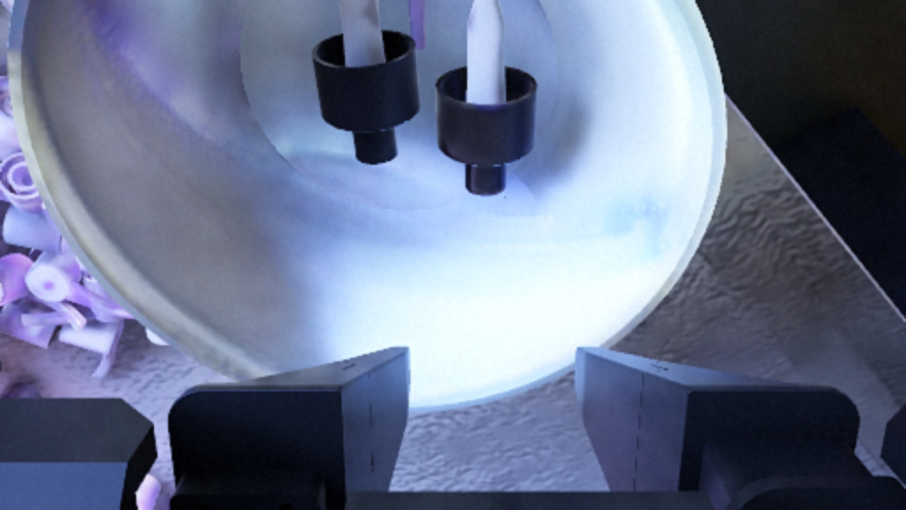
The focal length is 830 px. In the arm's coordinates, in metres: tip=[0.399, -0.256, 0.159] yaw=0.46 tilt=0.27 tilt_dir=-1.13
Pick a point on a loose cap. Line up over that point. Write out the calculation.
Loose cap: pixel (112, 332)
Where the gripper would land: (483, 178)
Error right in the picture ≈ -0.137 m
Error up in the picture ≈ -0.060 m
Picture right, in the arm's axes = (cos(yaw), sin(yaw)) = (cos(0.46), sin(0.46)) = (0.896, 0.444)
Picture up, in the arm's axes = (-sin(yaw), cos(yaw)) = (-0.444, 0.896)
Move = error right × picture right + error up × picture up = -0.137 × (0.896, 0.444) + (-0.060) × (-0.444, 0.896) = (-0.096, -0.115) m
Target = tip + move = (0.399, -0.256) + (-0.096, -0.115) = (0.303, -0.371) m
Length of the move = √((-0.096)² + (-0.115)²) = 0.150 m
Lined up before moving (within 0.02 m)? 0.150 ≥ 0.02, so no
